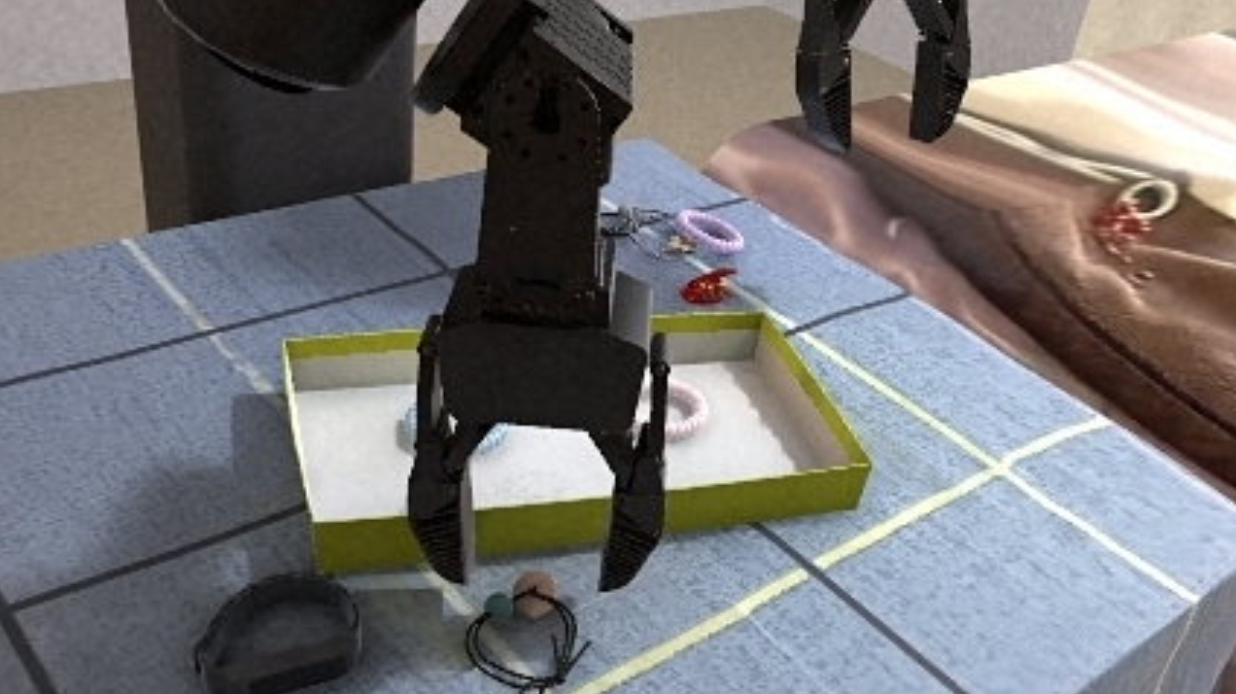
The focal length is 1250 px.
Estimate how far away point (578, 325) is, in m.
0.476
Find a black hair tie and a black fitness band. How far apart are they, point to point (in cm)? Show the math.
Black hair tie: pixel (529, 593), depth ≈ 56.7 cm
Black fitness band: pixel (266, 675), depth ≈ 50.4 cm
Offset across the image ≈ 9.9 cm
Depth offset = 56.7 − 50.4 = 6.3 cm
Distance = √(offset across the image² + depth offset²) = √(9.9² + 6.3²) = 11.7 cm
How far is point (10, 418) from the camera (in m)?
0.636
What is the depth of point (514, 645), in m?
0.559
